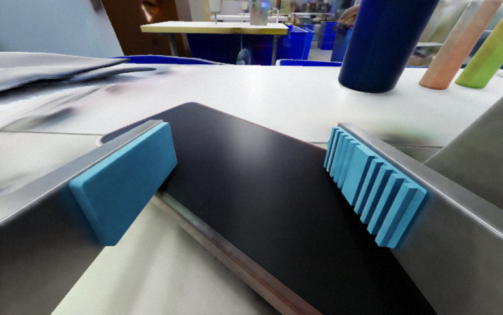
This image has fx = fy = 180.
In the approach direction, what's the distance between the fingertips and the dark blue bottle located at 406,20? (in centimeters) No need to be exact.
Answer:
Approx. 13 cm.
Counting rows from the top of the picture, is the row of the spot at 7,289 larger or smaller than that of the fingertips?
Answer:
The row number is larger for the spot at 7,289.
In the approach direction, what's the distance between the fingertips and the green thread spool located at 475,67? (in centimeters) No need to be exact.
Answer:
Approx. 18 cm.
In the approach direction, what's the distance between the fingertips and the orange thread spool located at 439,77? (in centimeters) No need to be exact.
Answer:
Approx. 17 cm.
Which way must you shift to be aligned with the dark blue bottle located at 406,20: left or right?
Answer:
Right!
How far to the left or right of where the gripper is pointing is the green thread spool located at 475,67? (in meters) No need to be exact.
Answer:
0.28 m right or so.
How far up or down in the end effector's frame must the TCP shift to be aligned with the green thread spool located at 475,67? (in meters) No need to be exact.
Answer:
Shift 0.03 m up.
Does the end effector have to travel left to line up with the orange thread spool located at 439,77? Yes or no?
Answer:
no
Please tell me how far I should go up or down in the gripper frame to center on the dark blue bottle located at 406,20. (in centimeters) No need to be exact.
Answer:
Shift 7 cm up.
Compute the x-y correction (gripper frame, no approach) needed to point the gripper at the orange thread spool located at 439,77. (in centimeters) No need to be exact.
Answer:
Shift 23 cm right and 2 cm up.
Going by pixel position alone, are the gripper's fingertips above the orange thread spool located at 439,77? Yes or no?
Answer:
No.
